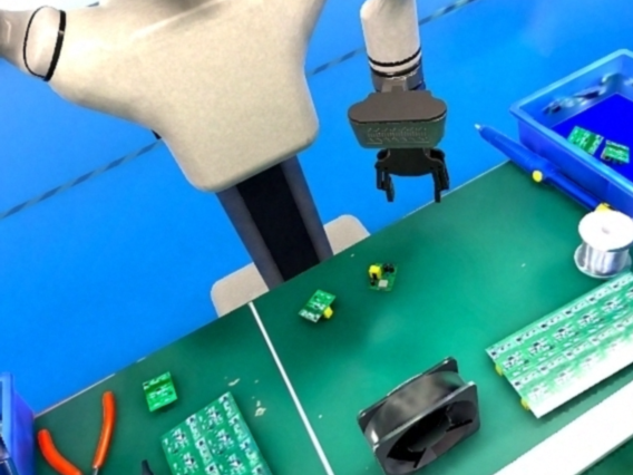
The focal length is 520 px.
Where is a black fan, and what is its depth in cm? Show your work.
Position in the image: (417, 405)
Endpoints: (372, 452), (474, 384)
Span in the image = √((474 - 372)² + (452 - 384)²) = 123 px
True span ≈ 11.9 cm
Depth = focal length × true span / span in the image = 520 × 11.9 / 123 = 50.3 cm
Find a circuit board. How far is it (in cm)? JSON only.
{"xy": [320, 304], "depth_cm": 74.2}
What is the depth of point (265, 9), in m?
0.615
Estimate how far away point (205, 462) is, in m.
0.620
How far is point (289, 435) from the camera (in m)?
0.640
